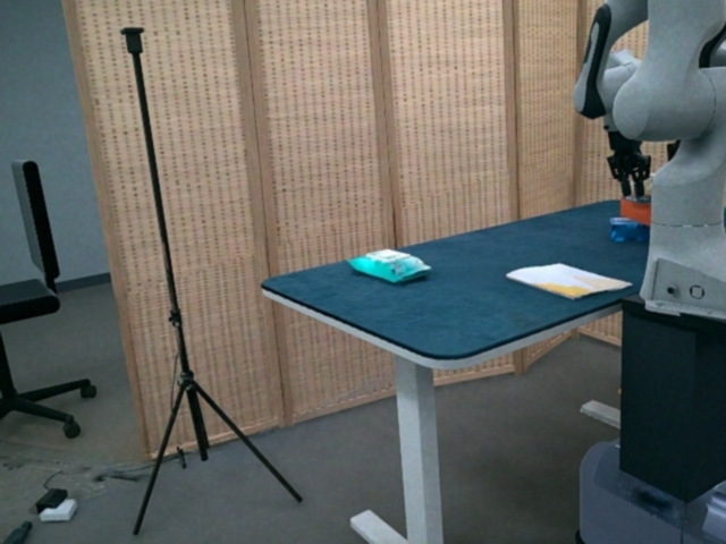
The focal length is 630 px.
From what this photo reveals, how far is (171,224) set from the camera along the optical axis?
6.748ft

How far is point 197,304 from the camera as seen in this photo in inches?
84.79

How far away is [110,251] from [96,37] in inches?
25.00

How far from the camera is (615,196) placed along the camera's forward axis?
2671 millimetres

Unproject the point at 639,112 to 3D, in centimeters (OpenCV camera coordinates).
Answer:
(43.0, -24.8, 98.5)

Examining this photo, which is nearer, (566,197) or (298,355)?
(298,355)

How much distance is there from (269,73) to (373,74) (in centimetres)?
37.5

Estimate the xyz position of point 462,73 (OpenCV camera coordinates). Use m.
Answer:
(0.361, -0.724, 2.303)

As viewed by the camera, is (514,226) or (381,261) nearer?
(381,261)

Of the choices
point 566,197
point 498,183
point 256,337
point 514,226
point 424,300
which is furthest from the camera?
point 566,197

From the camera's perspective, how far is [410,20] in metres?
2.211

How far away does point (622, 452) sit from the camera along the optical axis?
1216 mm

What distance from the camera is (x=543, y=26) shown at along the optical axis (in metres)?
2.466

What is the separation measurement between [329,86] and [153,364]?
1119 mm

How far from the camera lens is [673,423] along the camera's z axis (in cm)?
110.6

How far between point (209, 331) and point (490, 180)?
3.894 ft

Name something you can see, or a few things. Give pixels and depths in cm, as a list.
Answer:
- blue cookie box (623, 230): 162.3 cm
- white rectangular block (68, 506): 194.3 cm
- teal wet wipes pack (402, 266): 142.2 cm
- black tripod (188, 377): 191.1 cm

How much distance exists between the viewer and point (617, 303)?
1186mm
